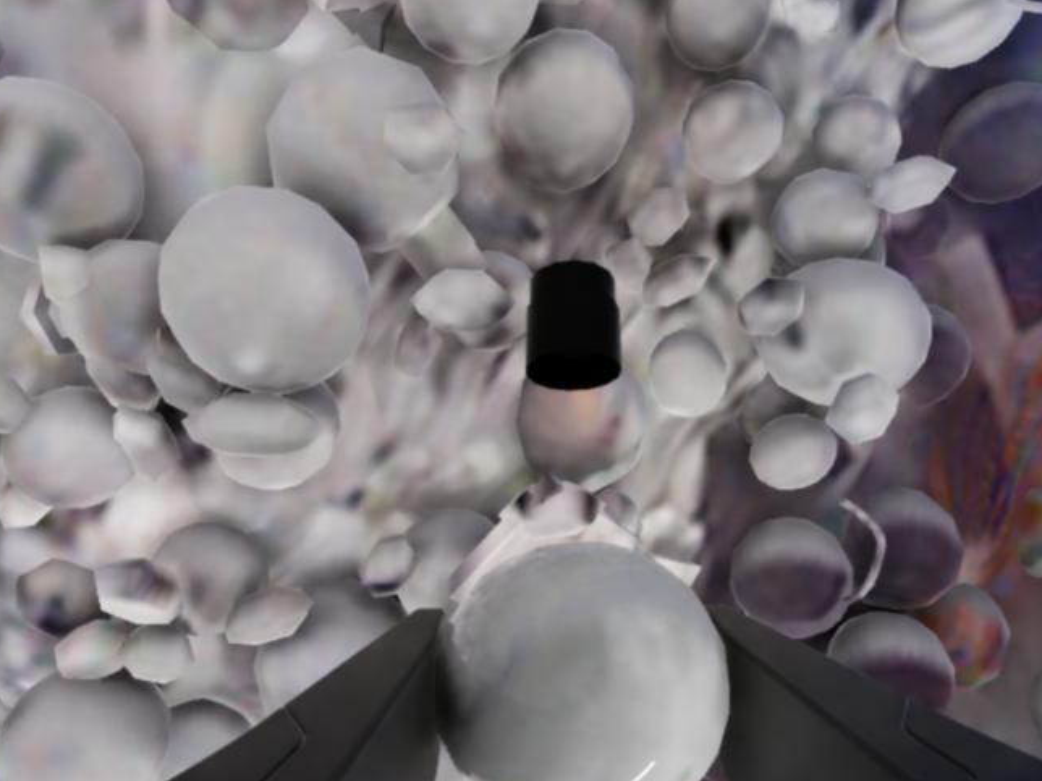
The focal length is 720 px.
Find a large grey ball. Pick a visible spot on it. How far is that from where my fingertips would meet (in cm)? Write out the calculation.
Where the fingertips would meet: pixel (560, 641), depth ≈ 10.7 cm
Large grey ball: pixel (581, 744), depth ≈ 7.6 cm
Forward = object depth - fingertip depth = 7.6 - 10.7 = -3.1 cm
Right of the fingertips ≈ 0.1 cm
Down from the fingertips ≈ 0.2 cm
Total distance = √(forward² + right² + down²) = √((-3.1)² + 0.1² + 0.2²) = 3.1 cm
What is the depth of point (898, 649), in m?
0.18
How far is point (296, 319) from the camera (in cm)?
10.2
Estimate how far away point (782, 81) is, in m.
0.18
